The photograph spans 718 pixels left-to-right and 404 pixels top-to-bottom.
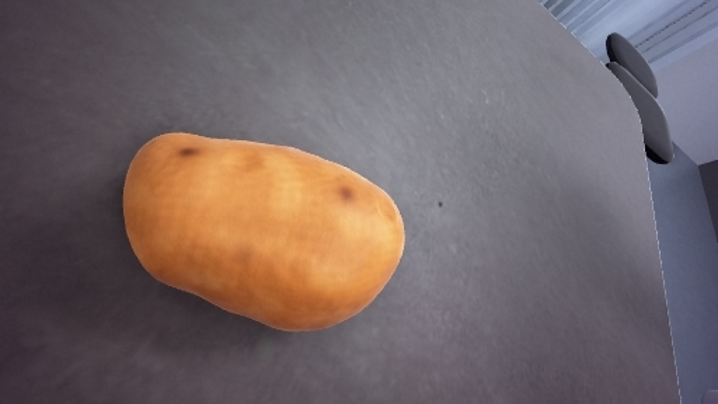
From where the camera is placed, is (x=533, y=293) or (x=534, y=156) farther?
(x=534, y=156)

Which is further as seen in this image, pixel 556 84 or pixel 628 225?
pixel 556 84

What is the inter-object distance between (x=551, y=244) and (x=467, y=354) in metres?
0.119

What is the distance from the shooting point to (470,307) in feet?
0.542

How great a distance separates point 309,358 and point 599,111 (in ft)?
1.354

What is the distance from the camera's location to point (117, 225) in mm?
109

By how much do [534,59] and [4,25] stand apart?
39.7 centimetres

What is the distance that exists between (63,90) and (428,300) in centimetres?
19.3

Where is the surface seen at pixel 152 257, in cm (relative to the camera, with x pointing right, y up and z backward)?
(-5.8, -1.6, -7.9)

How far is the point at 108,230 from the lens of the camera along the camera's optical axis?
10.7cm

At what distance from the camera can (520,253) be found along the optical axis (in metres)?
0.198

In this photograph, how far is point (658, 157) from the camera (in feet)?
3.925

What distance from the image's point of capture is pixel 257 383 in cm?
11.1

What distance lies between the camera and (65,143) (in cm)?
11.0

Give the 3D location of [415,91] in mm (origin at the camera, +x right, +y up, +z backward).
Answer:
(42, 81, -207)

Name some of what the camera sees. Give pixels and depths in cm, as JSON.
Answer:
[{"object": "brown potato", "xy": [295, 227], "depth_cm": 8.1}]

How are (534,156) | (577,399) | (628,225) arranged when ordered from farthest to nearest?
1. (628,225)
2. (534,156)
3. (577,399)

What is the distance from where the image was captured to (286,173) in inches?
3.36
